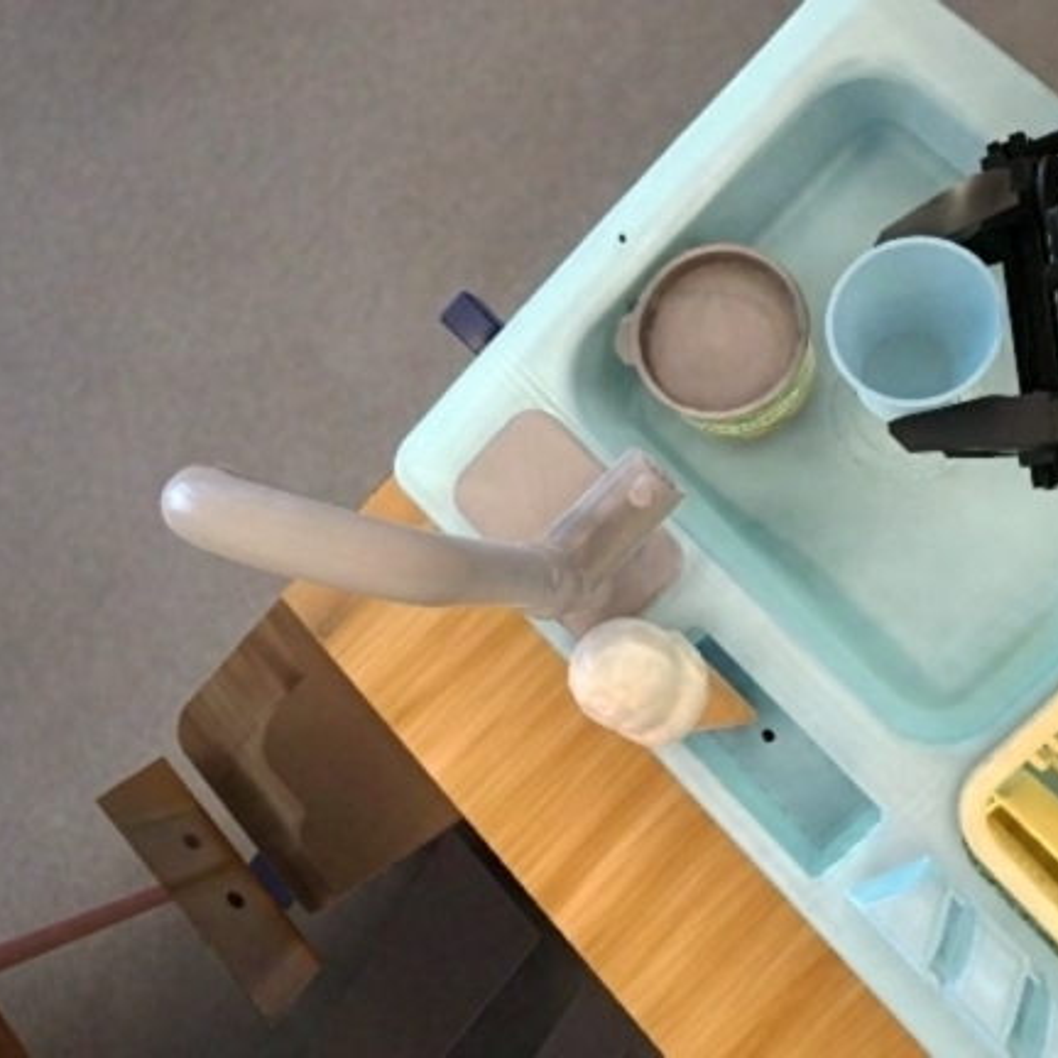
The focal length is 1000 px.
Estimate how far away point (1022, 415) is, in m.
0.268
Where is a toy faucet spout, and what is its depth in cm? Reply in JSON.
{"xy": [375, 571], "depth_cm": 23.2}
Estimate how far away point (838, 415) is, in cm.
41.6
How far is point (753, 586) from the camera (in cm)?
37.1
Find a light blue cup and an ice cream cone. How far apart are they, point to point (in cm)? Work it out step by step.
Light blue cup: pixel (909, 329), depth ≈ 33.8 cm
Ice cream cone: pixel (628, 686), depth ≈ 32.0 cm
Gap in the image plane ≈ 15.1 cm
Depth gap = 33.8 - 32.0 = 1.8 cm
Straight-line distance = √(gap in the image plane² + depth gap²) = √(15.1² + 1.8²) = 15.2 cm
